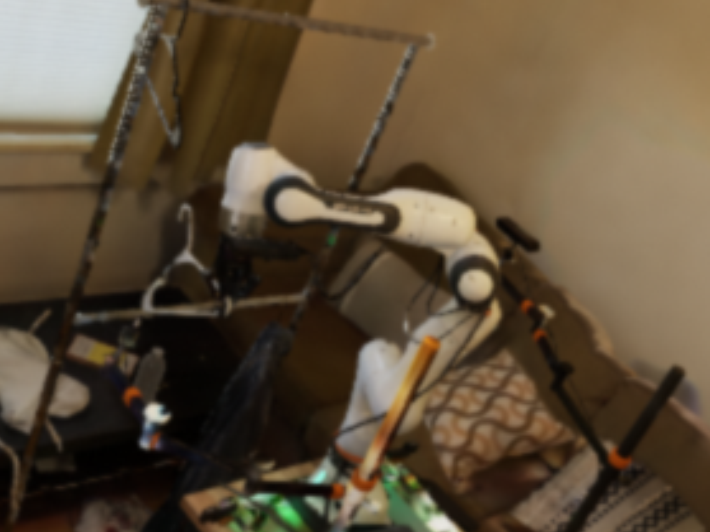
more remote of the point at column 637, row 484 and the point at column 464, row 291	The point at column 637, row 484.
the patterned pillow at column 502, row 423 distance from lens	334 cm.
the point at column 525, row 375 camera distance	350 cm.
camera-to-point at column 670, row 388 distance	226 cm.
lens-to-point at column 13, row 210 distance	360 cm.
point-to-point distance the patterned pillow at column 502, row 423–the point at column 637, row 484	45 cm.
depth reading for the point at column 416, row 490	265 cm.
